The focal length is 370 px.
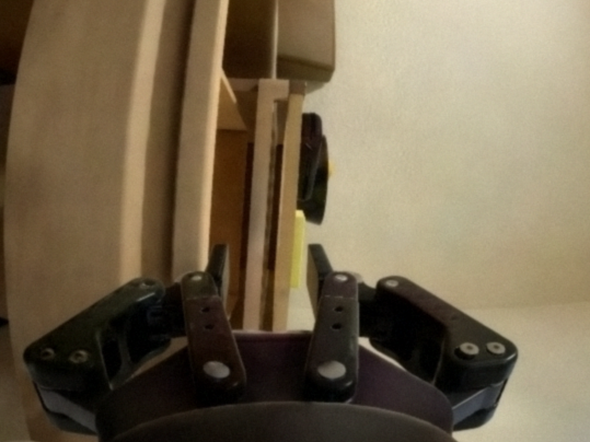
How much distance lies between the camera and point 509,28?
107.6 centimetres

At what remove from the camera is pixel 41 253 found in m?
0.192

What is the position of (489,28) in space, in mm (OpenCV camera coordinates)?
(713, -668, 1072)

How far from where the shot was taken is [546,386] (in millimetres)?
590

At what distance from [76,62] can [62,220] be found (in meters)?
0.098

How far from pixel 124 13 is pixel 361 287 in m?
0.203

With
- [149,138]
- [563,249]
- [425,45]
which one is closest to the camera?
[149,138]

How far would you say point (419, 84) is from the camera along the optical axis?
3.523 ft

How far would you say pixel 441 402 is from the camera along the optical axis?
0.075 meters

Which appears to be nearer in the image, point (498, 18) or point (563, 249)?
point (498, 18)

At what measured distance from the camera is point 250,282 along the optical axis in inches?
18.75

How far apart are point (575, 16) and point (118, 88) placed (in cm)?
177.2

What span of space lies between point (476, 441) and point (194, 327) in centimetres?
56.6

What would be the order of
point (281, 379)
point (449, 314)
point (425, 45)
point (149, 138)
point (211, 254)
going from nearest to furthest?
point (281, 379)
point (449, 314)
point (211, 254)
point (149, 138)
point (425, 45)

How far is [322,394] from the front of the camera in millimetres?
73

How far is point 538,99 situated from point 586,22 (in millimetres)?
561

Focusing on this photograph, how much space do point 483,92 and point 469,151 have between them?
0.217 m

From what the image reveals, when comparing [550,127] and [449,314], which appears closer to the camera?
[449,314]

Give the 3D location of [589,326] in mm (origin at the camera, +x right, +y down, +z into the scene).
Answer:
(963, 351, 906)

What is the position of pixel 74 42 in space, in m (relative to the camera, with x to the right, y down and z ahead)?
(-0.136, -0.111, 0.182)

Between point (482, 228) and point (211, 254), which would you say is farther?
point (482, 228)

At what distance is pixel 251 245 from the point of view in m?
0.472

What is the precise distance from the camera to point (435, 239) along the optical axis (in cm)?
111.7
